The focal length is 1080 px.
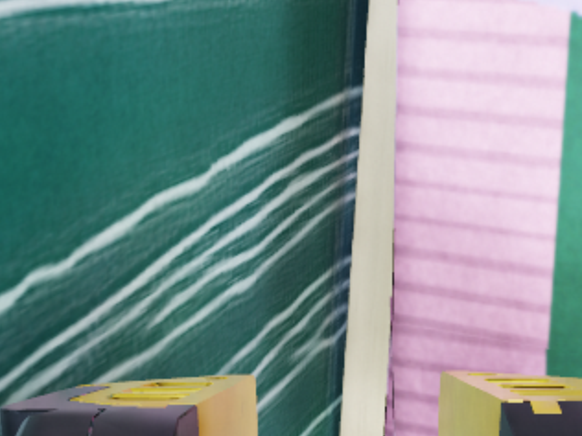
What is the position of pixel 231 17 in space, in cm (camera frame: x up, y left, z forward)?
(4.3, 1.3, 23.2)

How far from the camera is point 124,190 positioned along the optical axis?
8.21 inches

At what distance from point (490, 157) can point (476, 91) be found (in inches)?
0.48

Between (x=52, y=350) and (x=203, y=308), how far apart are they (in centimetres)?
5.2

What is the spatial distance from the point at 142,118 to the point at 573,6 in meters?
0.083

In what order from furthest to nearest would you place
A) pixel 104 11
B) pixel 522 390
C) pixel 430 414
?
pixel 430 414
pixel 104 11
pixel 522 390

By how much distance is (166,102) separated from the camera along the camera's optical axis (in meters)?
0.216

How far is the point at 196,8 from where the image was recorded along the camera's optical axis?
0.720 feet

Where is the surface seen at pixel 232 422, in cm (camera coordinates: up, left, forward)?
(-3.3, 0.9, 17.4)

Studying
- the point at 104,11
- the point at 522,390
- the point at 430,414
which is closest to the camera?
the point at 522,390

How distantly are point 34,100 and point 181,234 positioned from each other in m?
0.057

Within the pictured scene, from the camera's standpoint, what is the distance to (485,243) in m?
0.198

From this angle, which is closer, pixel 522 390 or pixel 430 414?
pixel 522 390

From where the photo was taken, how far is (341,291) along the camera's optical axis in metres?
0.314

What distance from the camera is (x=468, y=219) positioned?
0.650 ft

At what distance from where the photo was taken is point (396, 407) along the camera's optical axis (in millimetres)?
217

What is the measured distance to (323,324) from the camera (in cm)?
30.6

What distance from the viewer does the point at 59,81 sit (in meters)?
0.186

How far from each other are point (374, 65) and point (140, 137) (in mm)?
95

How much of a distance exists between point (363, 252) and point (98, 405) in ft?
0.554

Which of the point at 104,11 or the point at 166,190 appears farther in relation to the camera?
the point at 166,190

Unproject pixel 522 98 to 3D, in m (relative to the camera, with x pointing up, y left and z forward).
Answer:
(0.021, -0.040, 0.187)

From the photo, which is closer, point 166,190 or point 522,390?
point 522,390
